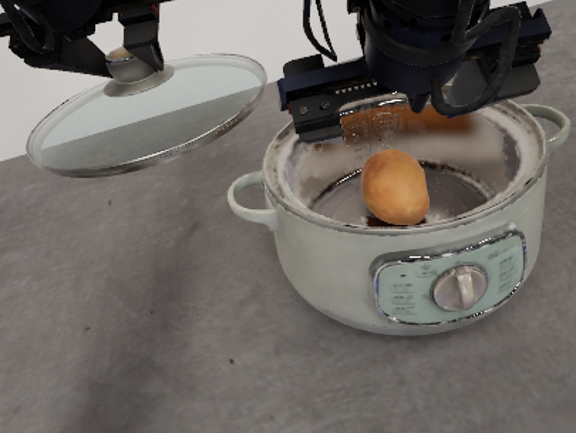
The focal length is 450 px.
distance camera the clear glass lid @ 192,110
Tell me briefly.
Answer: Close to 37.5 cm.
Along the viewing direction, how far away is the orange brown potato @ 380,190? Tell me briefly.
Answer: Depth: 42.3 cm.
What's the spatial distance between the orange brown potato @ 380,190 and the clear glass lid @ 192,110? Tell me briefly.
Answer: I'd say 18.3 cm.
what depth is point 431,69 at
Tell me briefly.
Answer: The depth is 24.1 cm.
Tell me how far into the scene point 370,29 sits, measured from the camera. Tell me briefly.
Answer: It's about 23.5 cm away.
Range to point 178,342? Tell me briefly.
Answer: About 45.0 cm.
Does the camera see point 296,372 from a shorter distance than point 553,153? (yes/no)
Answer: yes
